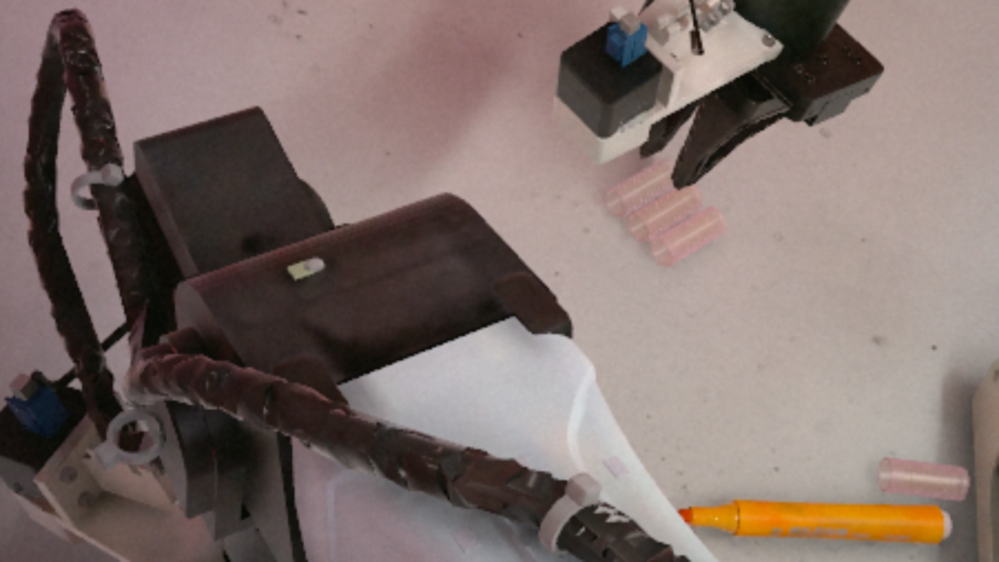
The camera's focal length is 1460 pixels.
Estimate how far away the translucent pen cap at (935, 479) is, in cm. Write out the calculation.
Actual size ≈ 4.0 cm
Opposite edges: (877, 473), (969, 484)
Apparent size = √((969 - 877)² + (484 - 473)²) = 93 px
Distance = focal length · actual size / apparent size = 1460 · 4.0 / 93 = 62.8 cm
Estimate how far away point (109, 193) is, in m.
0.395
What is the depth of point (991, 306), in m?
0.726
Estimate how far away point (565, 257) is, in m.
0.688
